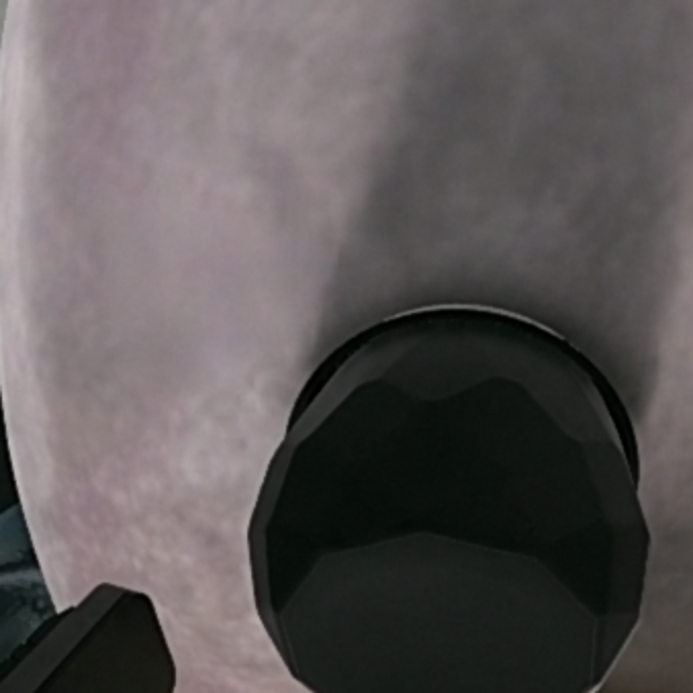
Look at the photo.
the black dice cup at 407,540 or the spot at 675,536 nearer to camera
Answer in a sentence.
For the black dice cup at 407,540 versus the spot at 675,536, closer to the camera is the black dice cup at 407,540.
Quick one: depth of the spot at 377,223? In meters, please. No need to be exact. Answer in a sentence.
The camera is separated from the spot at 377,223 by 0.13 meters.
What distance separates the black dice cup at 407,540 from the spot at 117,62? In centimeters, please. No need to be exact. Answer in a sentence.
In the real scene, the black dice cup at 407,540 and the spot at 117,62 are separated by 14 centimeters, point to point.
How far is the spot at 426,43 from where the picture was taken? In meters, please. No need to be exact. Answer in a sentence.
The spot at 426,43 lies at roughly 0.12 meters from the camera.
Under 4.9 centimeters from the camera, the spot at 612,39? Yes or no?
No
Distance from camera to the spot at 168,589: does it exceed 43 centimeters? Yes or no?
No
